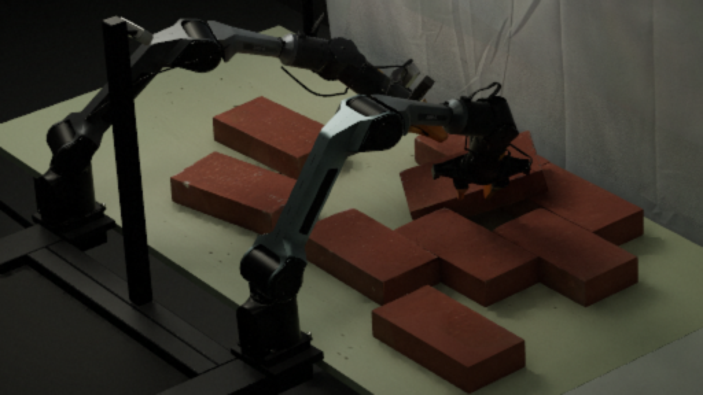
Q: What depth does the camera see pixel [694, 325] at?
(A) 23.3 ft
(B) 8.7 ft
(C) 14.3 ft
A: C
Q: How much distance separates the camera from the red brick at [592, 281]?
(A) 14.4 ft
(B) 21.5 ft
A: A
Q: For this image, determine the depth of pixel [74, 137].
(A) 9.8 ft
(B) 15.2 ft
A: B
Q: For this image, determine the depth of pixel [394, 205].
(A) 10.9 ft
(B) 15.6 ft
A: B
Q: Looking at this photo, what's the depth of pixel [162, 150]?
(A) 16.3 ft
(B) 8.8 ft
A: A
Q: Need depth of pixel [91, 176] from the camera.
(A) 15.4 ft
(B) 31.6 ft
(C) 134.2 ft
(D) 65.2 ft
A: A
